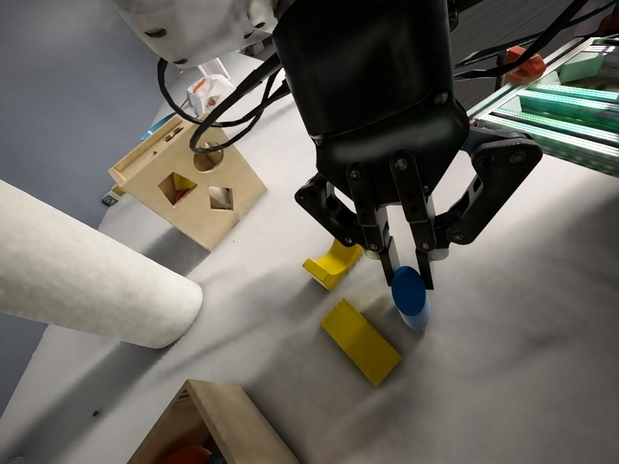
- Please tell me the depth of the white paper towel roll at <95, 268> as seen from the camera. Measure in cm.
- 19.8 centimeters.
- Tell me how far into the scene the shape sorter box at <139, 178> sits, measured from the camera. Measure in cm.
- 25.8 centimeters.
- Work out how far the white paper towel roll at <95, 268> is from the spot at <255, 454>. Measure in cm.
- 19.8 centimeters.
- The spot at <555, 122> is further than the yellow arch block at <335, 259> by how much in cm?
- 9.6 centimeters.
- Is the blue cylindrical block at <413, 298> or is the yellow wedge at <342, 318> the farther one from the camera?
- The yellow wedge.
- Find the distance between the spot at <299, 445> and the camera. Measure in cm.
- 16.3 centimeters.
